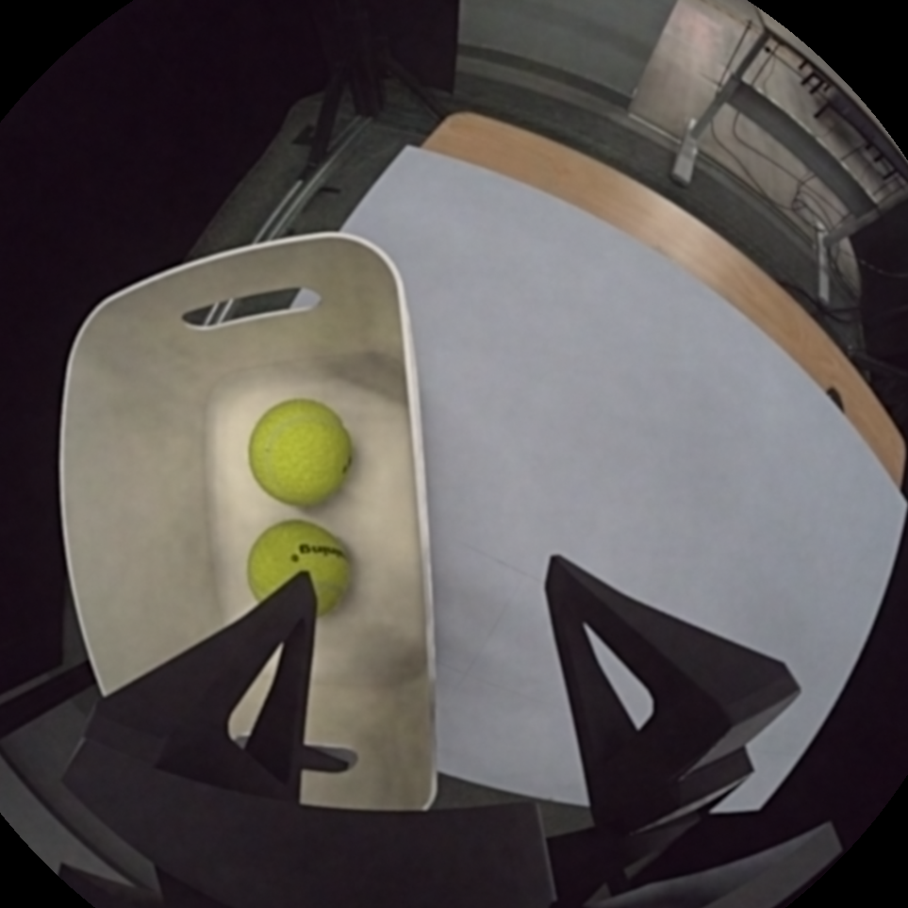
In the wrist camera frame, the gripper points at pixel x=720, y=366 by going up.
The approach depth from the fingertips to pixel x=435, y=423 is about seventeen centimetres.
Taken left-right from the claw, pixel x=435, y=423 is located one centimetre right.
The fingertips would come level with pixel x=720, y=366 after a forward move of eighteen centimetres.
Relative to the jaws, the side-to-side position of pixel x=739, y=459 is twenty-seven centimetres right.
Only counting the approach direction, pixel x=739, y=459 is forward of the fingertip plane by fourteen centimetres.
